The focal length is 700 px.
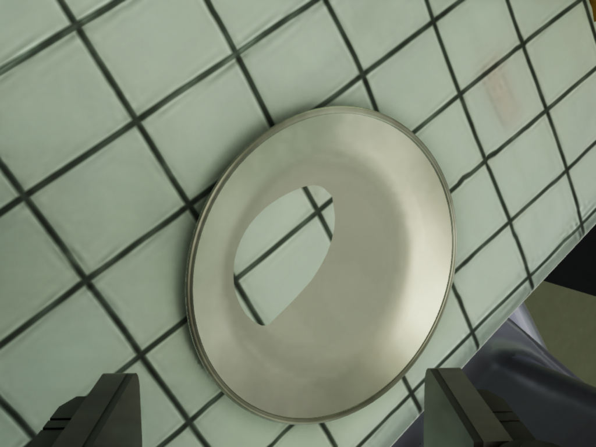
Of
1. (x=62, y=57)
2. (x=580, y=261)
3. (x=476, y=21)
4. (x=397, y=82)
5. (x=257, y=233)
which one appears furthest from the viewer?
(x=580, y=261)

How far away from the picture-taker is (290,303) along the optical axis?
0.965 ft

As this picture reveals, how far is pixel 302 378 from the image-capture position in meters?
0.301

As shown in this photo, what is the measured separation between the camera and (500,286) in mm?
362

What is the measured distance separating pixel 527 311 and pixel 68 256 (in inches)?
30.64

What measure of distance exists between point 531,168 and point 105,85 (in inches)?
8.64

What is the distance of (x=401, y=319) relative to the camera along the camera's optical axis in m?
0.324

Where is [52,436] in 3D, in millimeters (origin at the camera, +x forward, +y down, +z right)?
(127, 39, -44)

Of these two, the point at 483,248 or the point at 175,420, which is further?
the point at 483,248

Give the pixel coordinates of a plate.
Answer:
[407,237]

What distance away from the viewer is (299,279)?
29.4 centimetres

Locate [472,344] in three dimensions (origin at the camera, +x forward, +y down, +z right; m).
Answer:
(0.359, 0.062, 0.090)

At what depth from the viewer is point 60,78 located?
23.2 cm

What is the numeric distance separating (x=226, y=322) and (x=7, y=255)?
0.086 m

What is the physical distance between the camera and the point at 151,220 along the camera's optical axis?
0.255 m

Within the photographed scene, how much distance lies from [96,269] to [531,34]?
0.768 ft

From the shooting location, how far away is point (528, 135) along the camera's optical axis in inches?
13.82

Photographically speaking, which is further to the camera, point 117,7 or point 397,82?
point 397,82
